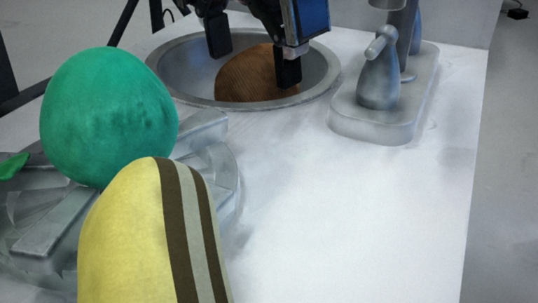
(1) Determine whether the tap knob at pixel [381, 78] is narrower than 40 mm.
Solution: Yes.
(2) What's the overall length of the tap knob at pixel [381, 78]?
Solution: Approximately 54 mm.
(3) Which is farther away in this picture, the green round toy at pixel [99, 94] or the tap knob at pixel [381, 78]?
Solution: The tap knob.
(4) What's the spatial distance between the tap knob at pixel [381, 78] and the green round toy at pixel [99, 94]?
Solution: Approximately 173 mm.
